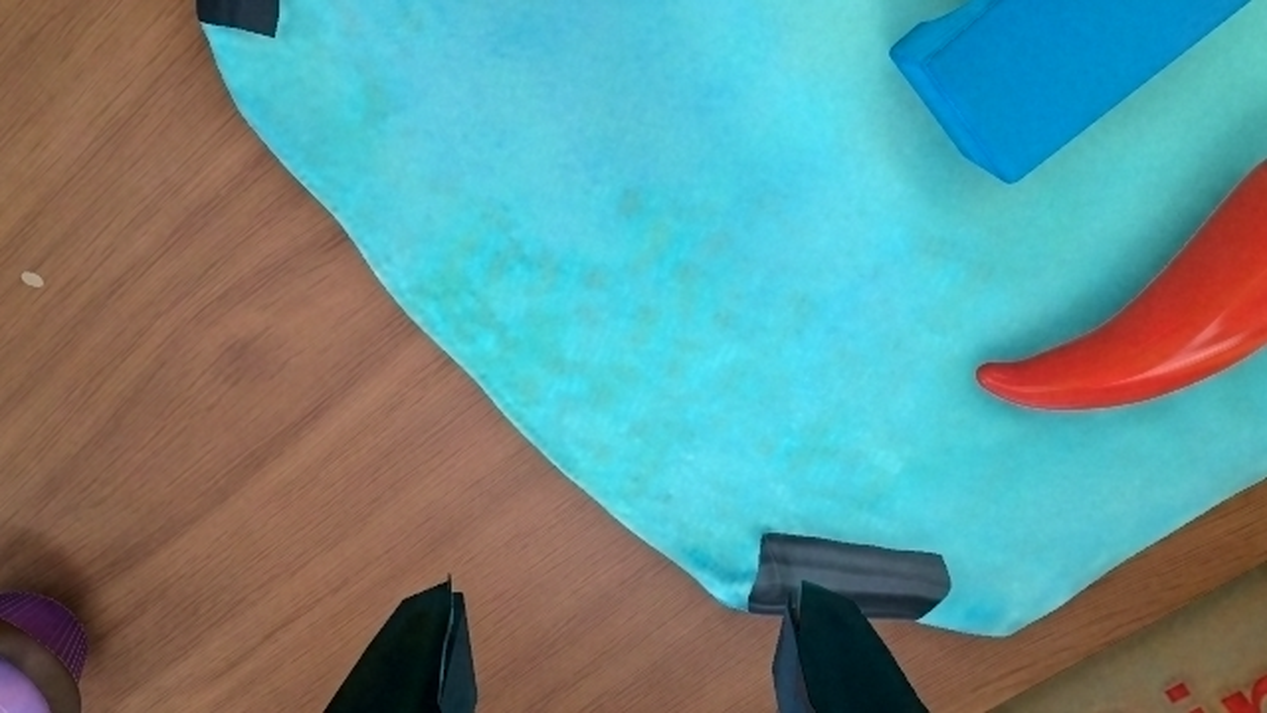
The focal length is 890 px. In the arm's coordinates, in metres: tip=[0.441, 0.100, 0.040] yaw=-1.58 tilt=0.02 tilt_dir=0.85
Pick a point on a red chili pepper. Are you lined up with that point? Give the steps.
Red chili pepper: pixel (1214, 323)
Spot straight below the gripper: (632, 433)
Gap right in the picture ~ 0.121 m
Gap up in the picture ~ 0.039 m
Picture right, in the arm's axes = (cos(yaw), sin(yaw)) = (cos(-1.58), sin(-1.58)) = (-0.009, -1.000)
Picture up, in the arm's axes = (-sin(yaw), cos(yaw)) = (1.000, -0.009)
Move = gap right * picture right + gap up * picture up = 0.121 * (-0.009, -1.000) + 0.039 * (1.000, -0.009) = (0.038, -0.121) m
Goal = tip + move = (0.441, 0.100) + (0.038, -0.121) = (0.479, -0.021) m
Length of the move = sqrt(0.038**2 + (-0.121)**2) = 0.127 m
Lined up (within 0.02 m)? 0.127 >= 0.02, so no
